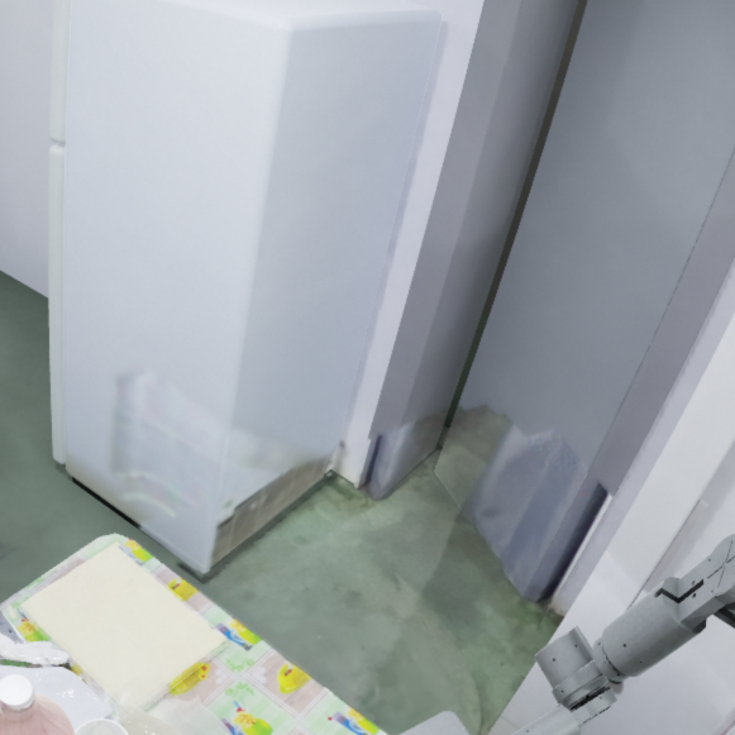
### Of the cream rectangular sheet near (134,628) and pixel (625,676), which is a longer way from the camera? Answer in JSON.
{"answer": "cream rectangular sheet near (134,628)"}

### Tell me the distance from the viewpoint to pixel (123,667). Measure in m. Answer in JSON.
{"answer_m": 1.18}

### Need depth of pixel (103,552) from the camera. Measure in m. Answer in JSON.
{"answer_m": 1.36}

